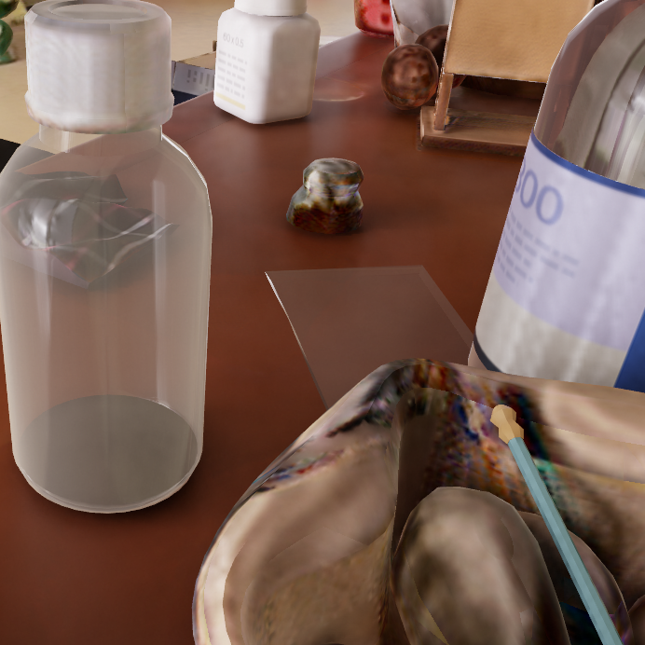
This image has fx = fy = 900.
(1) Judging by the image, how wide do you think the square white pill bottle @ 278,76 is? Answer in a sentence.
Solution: To grasp the square white pill bottle @ 278,76, the gripper must open about 51mm.
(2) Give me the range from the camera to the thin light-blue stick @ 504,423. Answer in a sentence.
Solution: From where the picture was taken, the thin light-blue stick @ 504,423 is about 165mm away.
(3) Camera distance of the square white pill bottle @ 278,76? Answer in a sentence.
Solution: The z-distance from the camera to the square white pill bottle @ 278,76 is 446mm.
